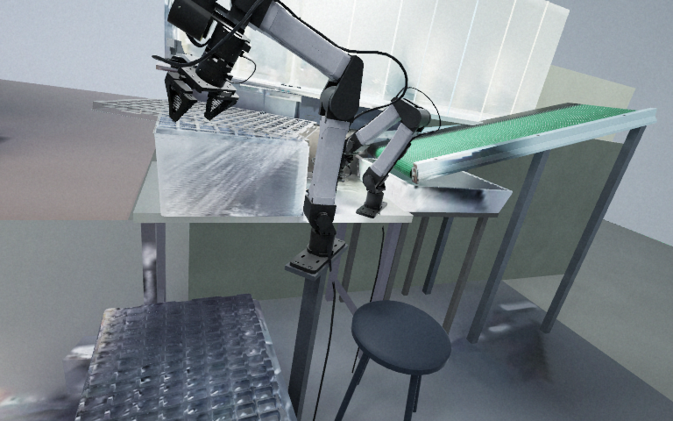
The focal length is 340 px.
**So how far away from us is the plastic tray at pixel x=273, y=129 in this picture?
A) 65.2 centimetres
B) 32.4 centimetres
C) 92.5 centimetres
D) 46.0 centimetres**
C

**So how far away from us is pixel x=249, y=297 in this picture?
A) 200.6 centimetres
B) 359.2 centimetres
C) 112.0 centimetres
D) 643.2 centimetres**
C

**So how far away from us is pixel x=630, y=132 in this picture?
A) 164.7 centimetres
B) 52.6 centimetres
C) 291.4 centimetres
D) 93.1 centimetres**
A

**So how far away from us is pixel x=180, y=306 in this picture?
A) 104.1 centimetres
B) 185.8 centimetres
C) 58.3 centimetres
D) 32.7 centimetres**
A

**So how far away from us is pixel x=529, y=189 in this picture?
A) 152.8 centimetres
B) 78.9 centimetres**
A

